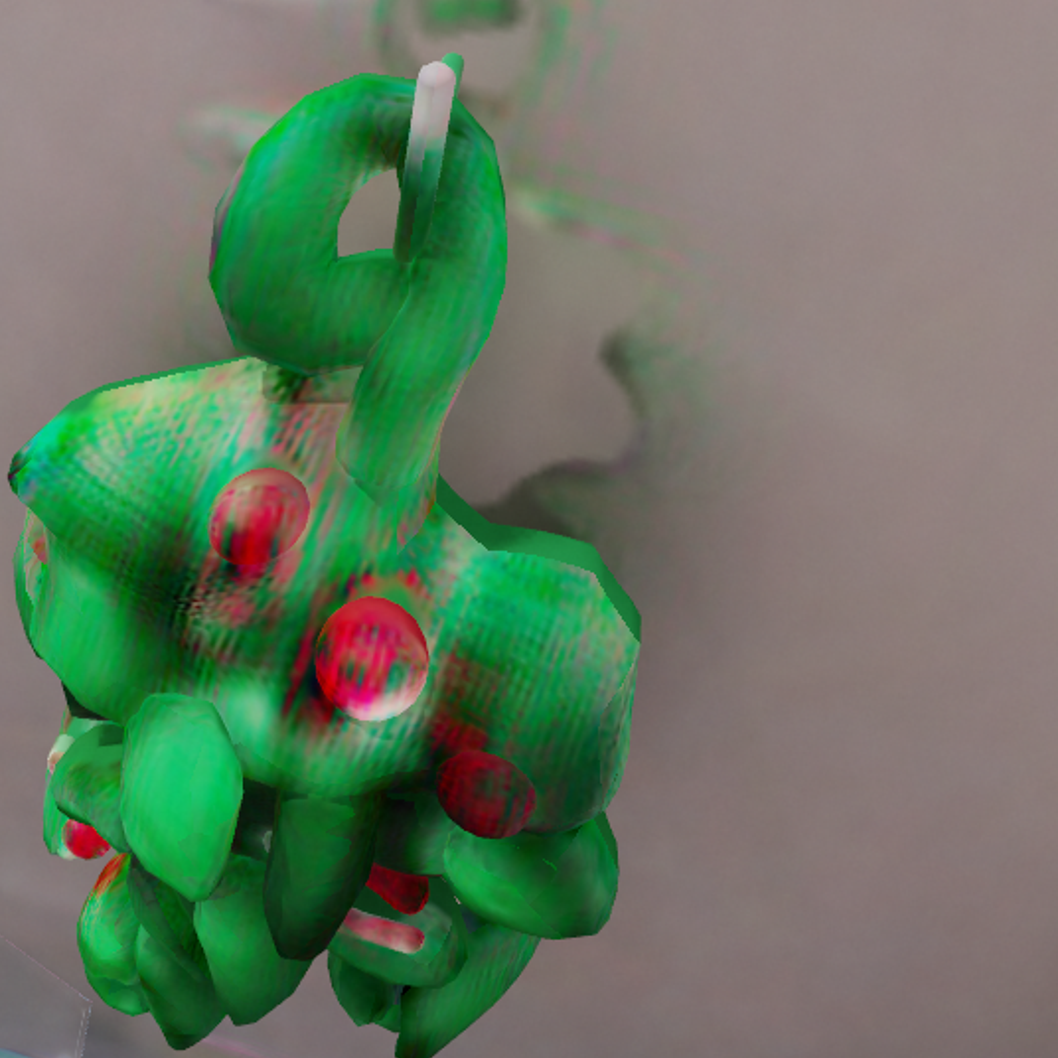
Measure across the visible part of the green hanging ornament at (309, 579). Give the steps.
True size: about 6.5 cm
Endpoints: (19, 613), (592, 546)
Size in the image = sqrt((592 - 19)^2 + (613 - 546)^2) = 577 px
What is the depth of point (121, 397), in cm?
13.3
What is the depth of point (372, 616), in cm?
11.8
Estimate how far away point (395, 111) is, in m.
0.114
